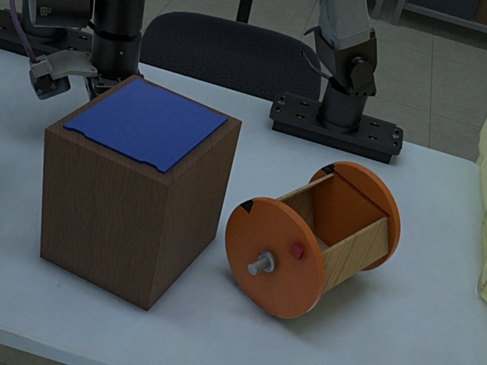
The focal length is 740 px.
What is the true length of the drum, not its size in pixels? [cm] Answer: 19.1 cm
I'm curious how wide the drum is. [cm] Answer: 11.4 cm
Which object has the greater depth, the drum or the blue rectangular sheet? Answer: The drum
